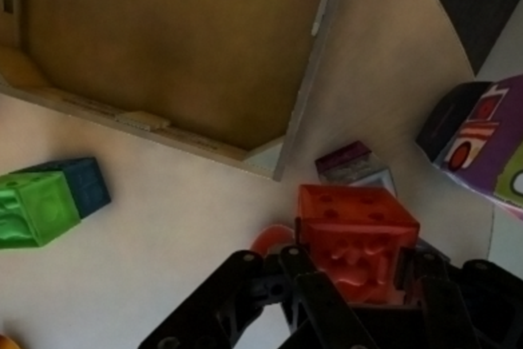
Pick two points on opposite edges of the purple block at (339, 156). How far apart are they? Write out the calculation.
Actual size ~ 5.4 cm
Opposite edges: (315, 166), (366, 145)
Apparent size = sqrt((366 - 315)**2 + (166 - 145)**2) = 55 px
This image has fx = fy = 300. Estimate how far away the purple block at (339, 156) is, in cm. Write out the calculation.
Depth = focal length * actual size / apparent size = 300 * 5.4 / 55 = 29.5 cm
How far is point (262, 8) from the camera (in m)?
0.27
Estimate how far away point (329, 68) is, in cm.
29.4
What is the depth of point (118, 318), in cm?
42.0
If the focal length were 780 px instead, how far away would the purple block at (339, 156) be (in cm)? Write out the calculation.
Depth = focal length * actual size / apparent size = 780 * 5.4 / 55 = 76.6 cm
